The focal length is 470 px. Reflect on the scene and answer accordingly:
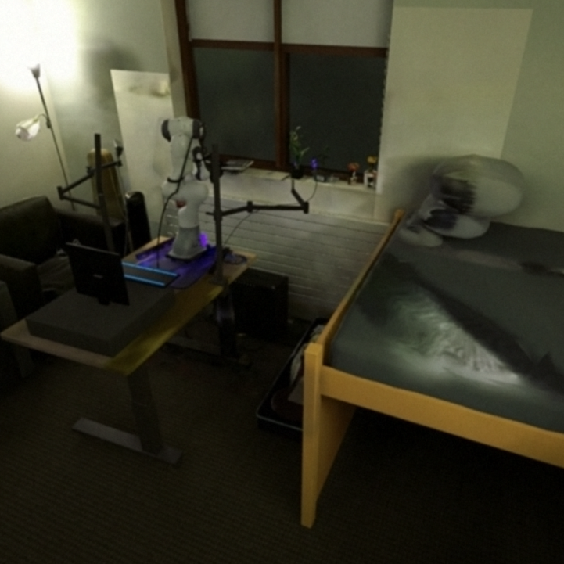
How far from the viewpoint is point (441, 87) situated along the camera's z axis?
2454 mm

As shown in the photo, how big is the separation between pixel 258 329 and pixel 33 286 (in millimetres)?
1443

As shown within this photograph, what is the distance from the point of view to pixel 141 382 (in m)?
2.19

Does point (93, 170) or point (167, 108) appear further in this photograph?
point (167, 108)

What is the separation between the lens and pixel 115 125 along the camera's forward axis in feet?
11.46

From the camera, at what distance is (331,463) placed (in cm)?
235.7

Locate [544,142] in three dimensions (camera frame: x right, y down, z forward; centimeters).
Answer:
(136.5, -72.2, 236.6)

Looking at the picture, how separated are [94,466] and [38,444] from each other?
0.38 m

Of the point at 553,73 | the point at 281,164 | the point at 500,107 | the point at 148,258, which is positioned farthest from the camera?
the point at 281,164

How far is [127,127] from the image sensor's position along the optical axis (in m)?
3.46

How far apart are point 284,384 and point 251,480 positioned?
25.86 inches

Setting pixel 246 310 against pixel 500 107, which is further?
pixel 246 310

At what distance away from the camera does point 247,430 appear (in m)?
2.67

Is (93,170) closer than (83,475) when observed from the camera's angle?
No

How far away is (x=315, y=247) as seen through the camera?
3195 millimetres

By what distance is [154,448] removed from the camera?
94.85 inches

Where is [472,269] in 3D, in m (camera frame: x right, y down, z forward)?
(0.871, -0.057, 2.099)

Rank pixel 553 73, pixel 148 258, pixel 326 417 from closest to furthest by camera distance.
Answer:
pixel 326 417, pixel 553 73, pixel 148 258

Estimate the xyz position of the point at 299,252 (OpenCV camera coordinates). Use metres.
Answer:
(0.123, -0.207, 3.270)

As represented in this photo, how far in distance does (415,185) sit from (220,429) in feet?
5.95

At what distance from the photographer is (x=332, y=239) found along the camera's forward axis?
3110 millimetres

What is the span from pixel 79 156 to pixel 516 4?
317.6 cm

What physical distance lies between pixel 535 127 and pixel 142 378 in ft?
7.58
